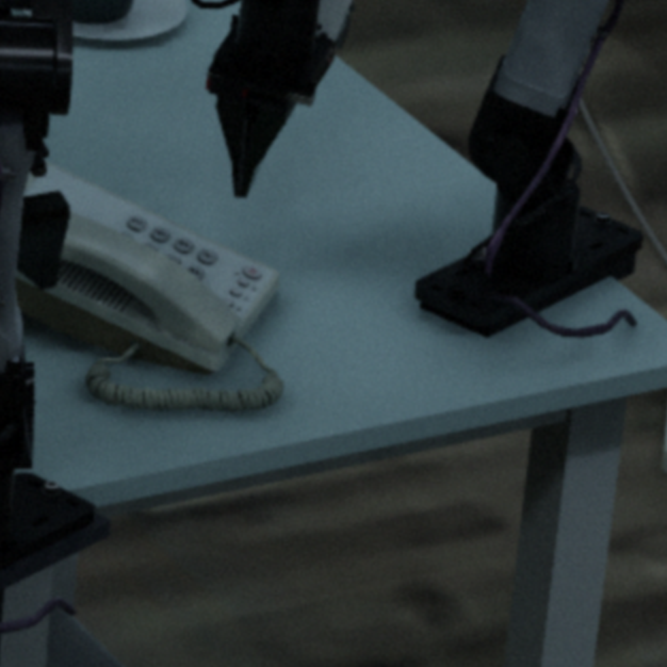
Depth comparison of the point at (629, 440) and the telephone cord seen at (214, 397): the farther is the point at (629, 440).
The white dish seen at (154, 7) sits 16ft from the camera.
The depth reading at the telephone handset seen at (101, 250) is 14ft.
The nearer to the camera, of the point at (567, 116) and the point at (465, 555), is the point at (567, 116).
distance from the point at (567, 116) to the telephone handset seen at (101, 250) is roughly 1ft
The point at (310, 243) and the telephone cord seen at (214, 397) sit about 1ft from each other.
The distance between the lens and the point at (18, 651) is 14ft.
